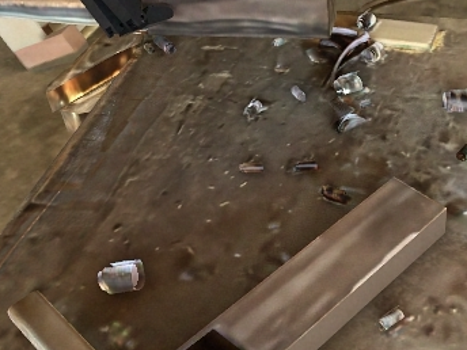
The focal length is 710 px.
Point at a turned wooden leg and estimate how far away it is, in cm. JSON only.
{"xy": [224, 14], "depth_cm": 76.7}
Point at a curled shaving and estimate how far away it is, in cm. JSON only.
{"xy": [111, 282], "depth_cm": 59.4}
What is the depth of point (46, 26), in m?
2.05
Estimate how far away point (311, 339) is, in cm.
53.6
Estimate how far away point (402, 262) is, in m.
0.60
